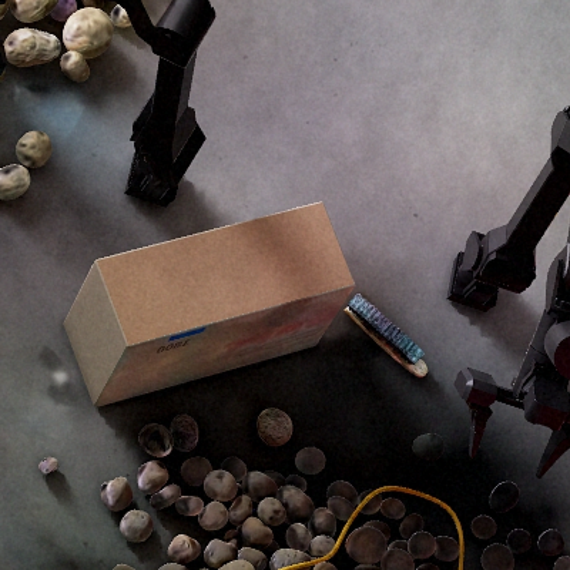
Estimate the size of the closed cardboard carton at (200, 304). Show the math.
Real span ≈ 36.6 cm
Endpoints: (69, 341), (346, 263)
Span in pixels = √((346 − 69)² + (341 − 263)²) = 288 px
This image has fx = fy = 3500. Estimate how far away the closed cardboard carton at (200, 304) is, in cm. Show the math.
Distance = focal length × real span ÷ span in pixels = 3500 × 36.6 ÷ 288 = 444.8 cm
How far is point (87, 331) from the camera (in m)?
4.42
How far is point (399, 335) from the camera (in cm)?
462.1
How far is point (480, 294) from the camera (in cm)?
465.2
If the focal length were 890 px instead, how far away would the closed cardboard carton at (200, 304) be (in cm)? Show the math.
Distance = focal length × real span ÷ span in pixels = 890 × 36.6 ÷ 288 = 113.1 cm
